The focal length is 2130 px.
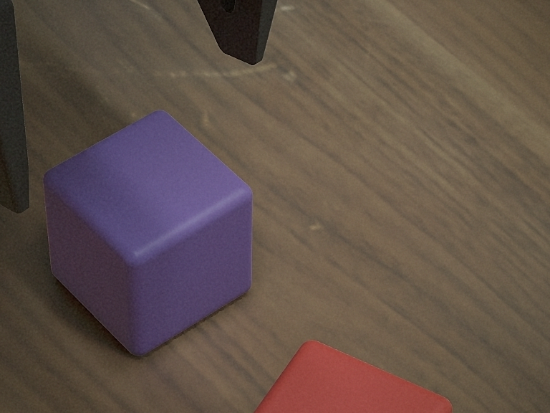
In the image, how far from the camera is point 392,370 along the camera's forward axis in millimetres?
575

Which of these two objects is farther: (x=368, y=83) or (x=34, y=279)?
(x=368, y=83)

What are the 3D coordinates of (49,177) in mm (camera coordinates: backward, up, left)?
(-566, 8, 60)

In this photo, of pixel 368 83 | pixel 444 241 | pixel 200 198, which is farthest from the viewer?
pixel 368 83

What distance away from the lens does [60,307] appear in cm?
58.9

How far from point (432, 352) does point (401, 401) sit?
0.215 ft

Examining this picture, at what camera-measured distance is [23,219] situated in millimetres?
611

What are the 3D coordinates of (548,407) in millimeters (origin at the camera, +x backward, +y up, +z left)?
(-568, -53, -73)

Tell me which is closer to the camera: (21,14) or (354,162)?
(354,162)

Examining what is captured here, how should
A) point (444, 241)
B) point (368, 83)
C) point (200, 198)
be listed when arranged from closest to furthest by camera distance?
point (200, 198) < point (444, 241) < point (368, 83)

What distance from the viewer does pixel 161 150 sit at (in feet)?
1.877

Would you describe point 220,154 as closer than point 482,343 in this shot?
No

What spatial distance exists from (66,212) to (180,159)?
3.4cm

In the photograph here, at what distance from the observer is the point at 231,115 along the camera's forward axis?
64.1 centimetres

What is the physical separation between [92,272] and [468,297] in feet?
0.347

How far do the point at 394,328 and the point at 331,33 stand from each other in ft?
0.394

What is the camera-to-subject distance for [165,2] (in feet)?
2.214

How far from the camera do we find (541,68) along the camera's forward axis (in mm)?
657

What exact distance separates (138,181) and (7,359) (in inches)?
2.41

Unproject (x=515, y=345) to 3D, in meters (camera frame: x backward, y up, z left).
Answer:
(-0.582, -0.038, -0.066)

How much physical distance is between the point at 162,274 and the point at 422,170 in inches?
4.09

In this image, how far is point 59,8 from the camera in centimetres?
67.2

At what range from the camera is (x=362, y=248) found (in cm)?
60.5
